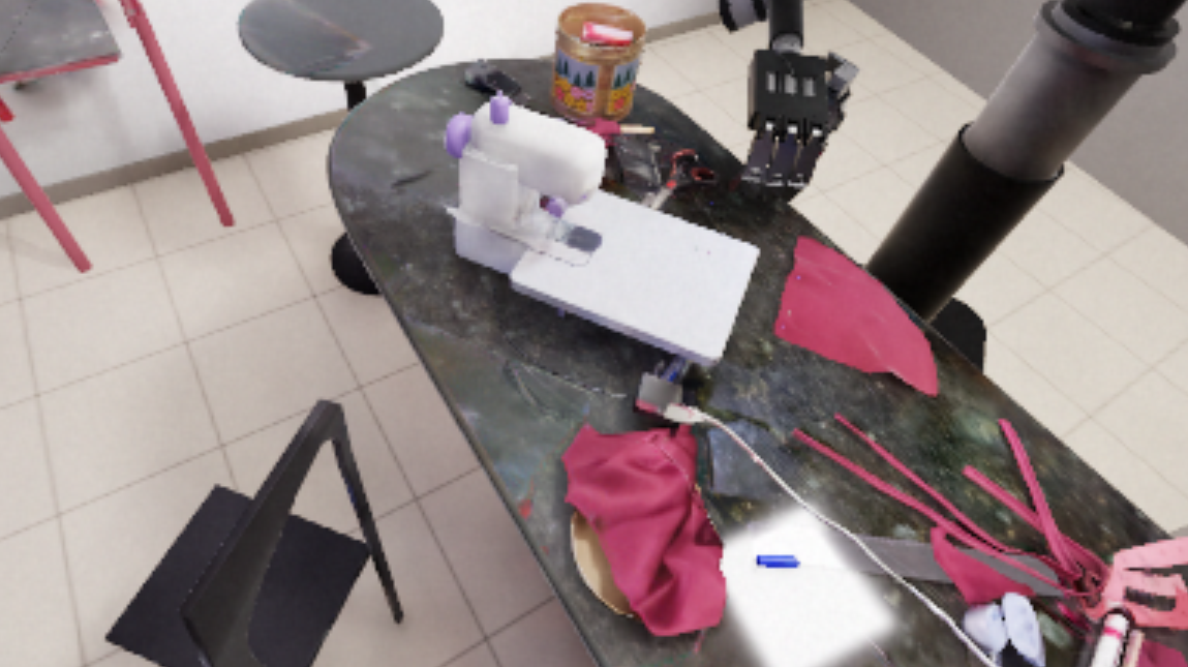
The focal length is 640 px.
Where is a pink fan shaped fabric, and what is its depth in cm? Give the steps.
Position in the image: (888, 339)
Opposite edges: (785, 284), (930, 344)
Size in pixels = √((930 - 785)² + (344 - 284)²) = 157 px
True size ≈ 20.1 cm
Depth = focal length · true size / size in pixels = 640 · 20.1 / 157 = 81.9 cm
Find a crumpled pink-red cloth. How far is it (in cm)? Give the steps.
Position in the image: (671, 594)
Opposite edges: (621, 434), (675, 635)
Size in pixels = √((675 - 621)² + (635 - 434)²) = 208 px
True size ≈ 21.3 cm
Depth = focal length · true size / size in pixels = 640 · 21.3 / 208 = 65.5 cm
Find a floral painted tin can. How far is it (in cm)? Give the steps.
Position in the image: (603, 82)
Opposite edges: (592, 123), (604, 3)
Size in pixels = √((604 - 592)² + (123 - 3)²) = 121 px
True size ≈ 20.3 cm
Depth = focal length · true size / size in pixels = 640 · 20.3 / 121 = 107.4 cm
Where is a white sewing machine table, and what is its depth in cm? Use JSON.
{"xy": [665, 308], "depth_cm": 76.5}
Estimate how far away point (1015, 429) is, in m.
0.785
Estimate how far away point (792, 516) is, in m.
0.693
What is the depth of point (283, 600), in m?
0.968
